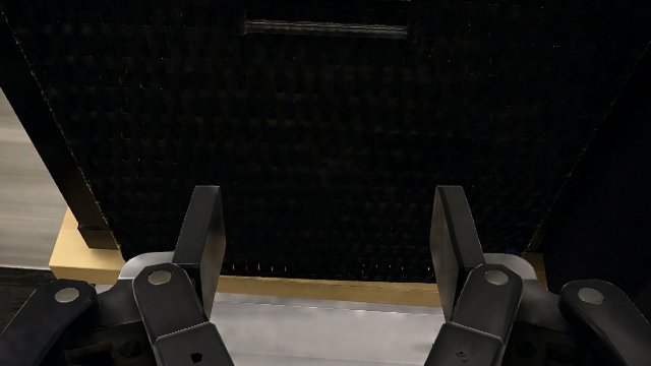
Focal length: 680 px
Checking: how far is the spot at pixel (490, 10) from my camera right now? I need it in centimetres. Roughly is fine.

31 cm.

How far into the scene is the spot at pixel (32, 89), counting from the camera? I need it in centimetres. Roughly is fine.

43 cm.

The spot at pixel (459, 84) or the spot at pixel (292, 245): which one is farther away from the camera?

The spot at pixel (292, 245).

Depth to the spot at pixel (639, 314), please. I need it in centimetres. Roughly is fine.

14 cm.

